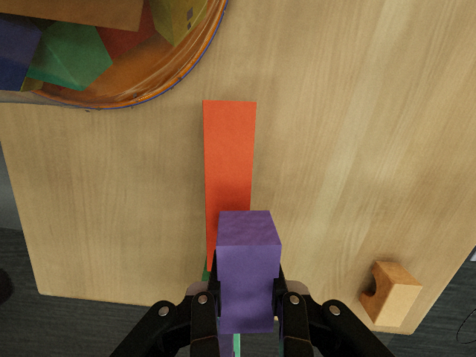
- Cam-frame TCP up/down to face the small wooden arch block at (390, 283): Down.
- the small wooden arch block at (390, 283) horizontal side vs hand: Right.
- axial distance tip to the small wooden arch block at (390, 283): 63 mm.
